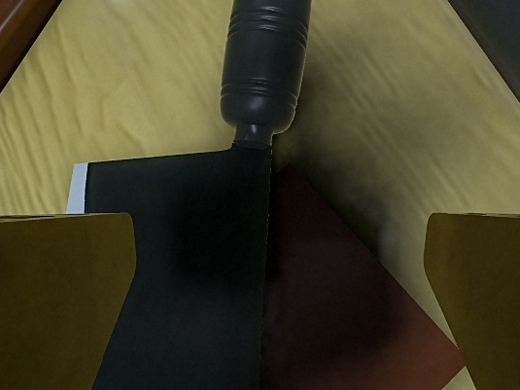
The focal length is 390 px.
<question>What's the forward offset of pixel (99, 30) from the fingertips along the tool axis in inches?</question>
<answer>5.8 inches</answer>
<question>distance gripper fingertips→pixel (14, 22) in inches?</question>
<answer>7.8 inches</answer>
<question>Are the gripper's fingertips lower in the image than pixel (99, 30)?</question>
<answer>Yes</answer>
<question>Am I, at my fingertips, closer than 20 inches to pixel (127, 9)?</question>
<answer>Yes</answer>
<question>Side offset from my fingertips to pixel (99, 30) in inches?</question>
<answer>Left by 3.8 inches</answer>
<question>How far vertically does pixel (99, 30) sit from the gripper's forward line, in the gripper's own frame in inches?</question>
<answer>Up by 2.1 inches</answer>
